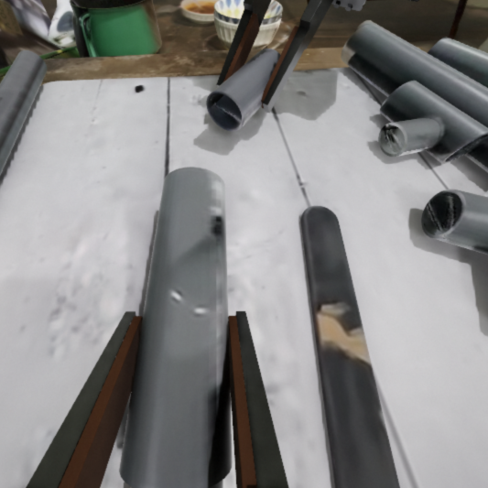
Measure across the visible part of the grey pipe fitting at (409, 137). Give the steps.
Physical span ≈ 2.2 cm
Edge pixels: (406, 120), (412, 152)
Span in the image = √((412 − 406)² + (152 − 120)²) = 33 px
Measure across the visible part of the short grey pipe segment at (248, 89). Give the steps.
Physical span ≈ 2.5 cm
Edge pixels: (233, 74), (261, 102)
Span in the image = √((261 − 233)² + (102 − 74)²) = 40 px
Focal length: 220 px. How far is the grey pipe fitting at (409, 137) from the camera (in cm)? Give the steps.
Depth = focal length × physical span ÷ span in the image = 220 × 2.2 ÷ 33 = 14.7 cm
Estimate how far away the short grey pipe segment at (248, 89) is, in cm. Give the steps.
Depth = focal length × physical span ÷ span in the image = 220 × 2.5 ÷ 40 = 13.8 cm
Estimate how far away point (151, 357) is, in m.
0.067
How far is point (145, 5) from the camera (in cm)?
48.5
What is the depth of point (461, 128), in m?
0.137
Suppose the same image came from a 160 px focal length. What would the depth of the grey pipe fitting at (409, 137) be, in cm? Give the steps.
Depth = focal length × physical span ÷ span in the image = 160 × 2.2 ÷ 33 = 10.7 cm
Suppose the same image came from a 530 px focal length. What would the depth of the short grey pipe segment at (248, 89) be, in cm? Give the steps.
Depth = focal length × physical span ÷ span in the image = 530 × 2.5 ÷ 40 = 33.1 cm
